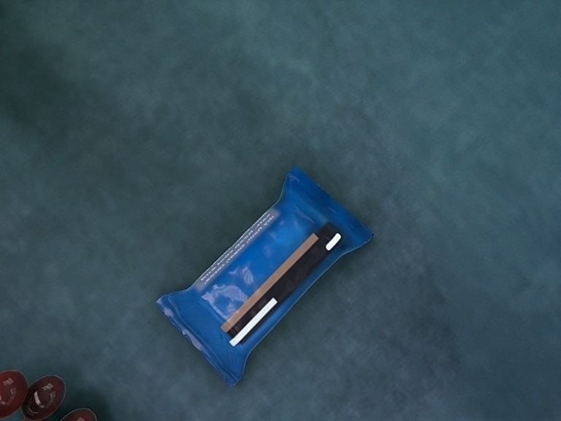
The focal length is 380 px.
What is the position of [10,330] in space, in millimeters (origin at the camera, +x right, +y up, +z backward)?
(-159, -70, -224)

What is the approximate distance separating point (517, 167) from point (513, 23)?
119 millimetres

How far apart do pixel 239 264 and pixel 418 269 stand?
122 mm

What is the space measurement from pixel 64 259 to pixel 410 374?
226 millimetres

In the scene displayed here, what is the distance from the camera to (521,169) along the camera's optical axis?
273 millimetres

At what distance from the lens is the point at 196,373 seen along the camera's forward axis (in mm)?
227

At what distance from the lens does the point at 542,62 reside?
0.294 m

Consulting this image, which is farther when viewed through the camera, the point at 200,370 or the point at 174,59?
the point at 174,59

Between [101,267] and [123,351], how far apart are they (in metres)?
0.052

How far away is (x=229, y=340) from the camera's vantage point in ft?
0.662

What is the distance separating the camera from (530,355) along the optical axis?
0.804 feet

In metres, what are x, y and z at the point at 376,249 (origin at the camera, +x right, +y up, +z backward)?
(0.063, -0.026, -0.252)

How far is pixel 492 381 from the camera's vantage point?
0.240 metres

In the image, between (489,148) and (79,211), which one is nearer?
(79,211)

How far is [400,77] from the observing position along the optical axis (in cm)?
28.1

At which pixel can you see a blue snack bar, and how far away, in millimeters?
[229, 308], 198 millimeters

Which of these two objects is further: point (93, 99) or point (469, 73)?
point (469, 73)

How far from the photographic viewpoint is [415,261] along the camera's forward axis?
0.252 metres
